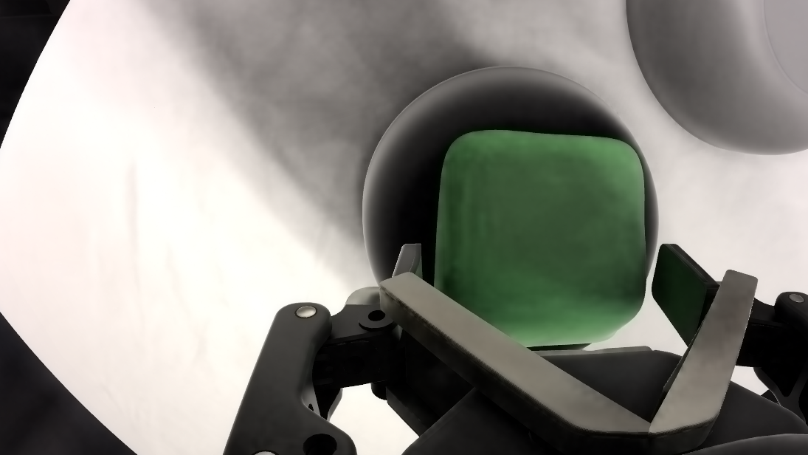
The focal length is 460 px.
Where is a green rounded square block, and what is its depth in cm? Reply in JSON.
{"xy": [544, 205], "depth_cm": 15.9}
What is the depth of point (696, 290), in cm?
12.9
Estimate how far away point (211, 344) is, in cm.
29.9
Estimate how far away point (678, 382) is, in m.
0.072
